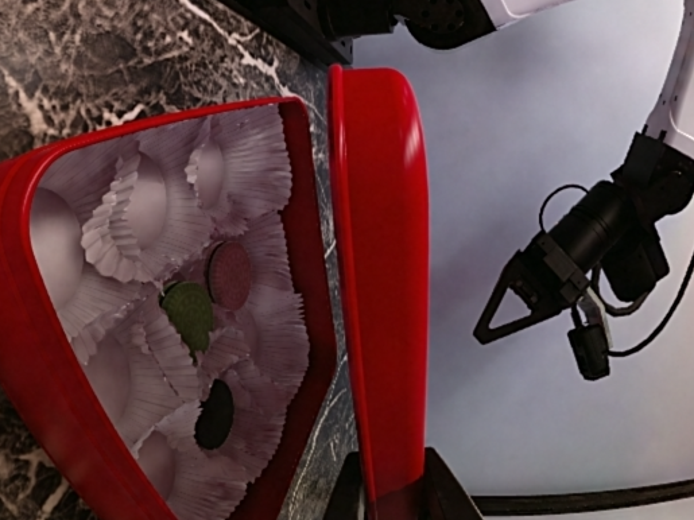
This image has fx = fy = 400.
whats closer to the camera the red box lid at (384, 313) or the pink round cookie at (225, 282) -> the red box lid
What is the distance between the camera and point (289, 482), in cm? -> ~19.1cm
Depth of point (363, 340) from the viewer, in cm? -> ~6.3cm
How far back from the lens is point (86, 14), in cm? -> ~12.1cm
